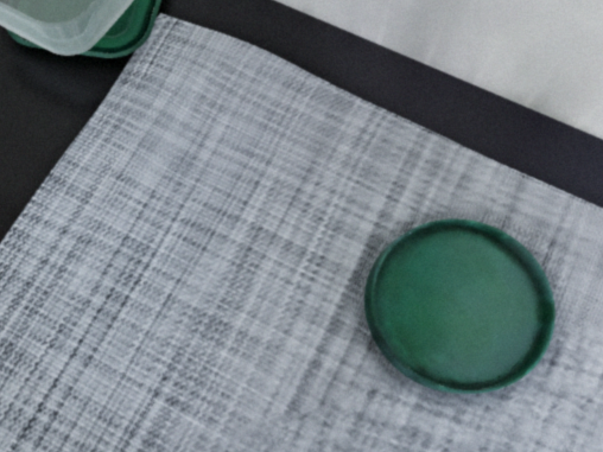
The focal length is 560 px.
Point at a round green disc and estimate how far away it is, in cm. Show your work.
Position in the image: (477, 337)
Edges: (364, 306), (554, 306)
Span in the image = 554 - 364 = 190 px
Physical span ≈ 9.1 cm
Distance = focal length × physical span / span in the image = 560 × 9.1 / 190 = 26.8 cm
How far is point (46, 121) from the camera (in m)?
0.314
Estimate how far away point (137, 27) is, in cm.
32.5
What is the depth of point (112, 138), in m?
0.305
